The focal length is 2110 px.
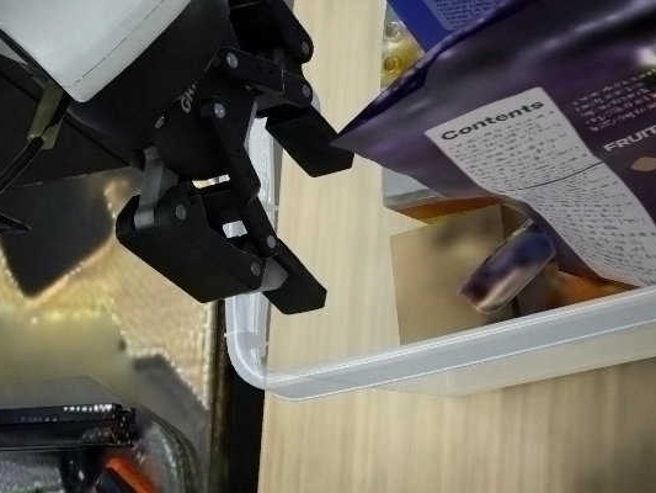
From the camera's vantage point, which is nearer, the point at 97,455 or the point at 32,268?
the point at 97,455

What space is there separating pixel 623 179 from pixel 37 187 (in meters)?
0.567

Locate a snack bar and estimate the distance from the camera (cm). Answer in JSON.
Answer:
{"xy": [495, 275], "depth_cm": 88.8}

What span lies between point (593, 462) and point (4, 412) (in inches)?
15.59

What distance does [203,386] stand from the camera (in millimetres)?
1177

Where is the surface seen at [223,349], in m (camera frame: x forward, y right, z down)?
(1.184, -0.059, 0.058)

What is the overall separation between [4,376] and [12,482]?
76mm

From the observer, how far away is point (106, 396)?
1.192 m

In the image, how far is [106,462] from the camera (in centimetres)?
118.1

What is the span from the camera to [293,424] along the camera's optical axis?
1.046 meters

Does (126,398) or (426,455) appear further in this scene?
(126,398)

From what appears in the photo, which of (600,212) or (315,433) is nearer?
(600,212)

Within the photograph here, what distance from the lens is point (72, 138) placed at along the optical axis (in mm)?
2388

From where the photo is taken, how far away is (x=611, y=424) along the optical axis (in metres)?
0.943

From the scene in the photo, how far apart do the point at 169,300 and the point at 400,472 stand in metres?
0.250

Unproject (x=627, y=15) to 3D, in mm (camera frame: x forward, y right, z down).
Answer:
(694, 98, -76)

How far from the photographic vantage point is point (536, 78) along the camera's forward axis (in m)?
0.723

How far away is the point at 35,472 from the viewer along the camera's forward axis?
1.210 metres
